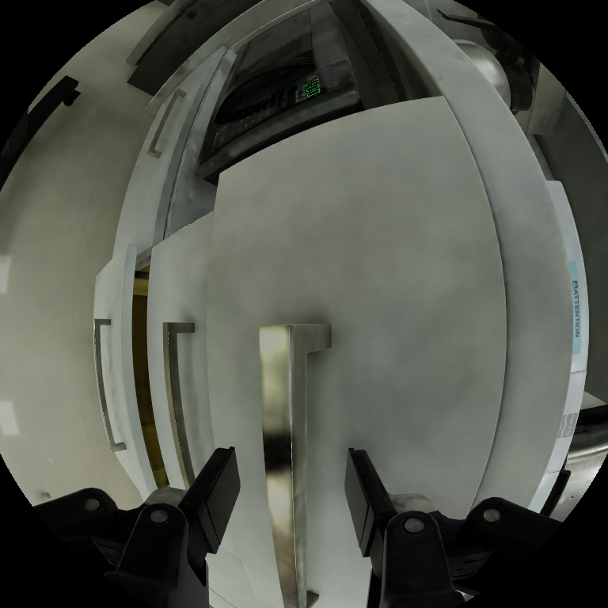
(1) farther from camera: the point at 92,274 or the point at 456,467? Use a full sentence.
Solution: Given the point at 92,274 and the point at 456,467, the farther one from the lens is the point at 92,274.
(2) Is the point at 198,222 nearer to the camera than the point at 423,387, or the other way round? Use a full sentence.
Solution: Looking at the point at 423,387 and the point at 198,222, what sits nearer the lens is the point at 423,387.
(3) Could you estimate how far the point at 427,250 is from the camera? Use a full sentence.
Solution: The scene depth at the point at 427,250 is 7.7 centimeters.
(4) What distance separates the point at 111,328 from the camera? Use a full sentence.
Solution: The scene depth at the point at 111,328 is 28.9 centimeters.
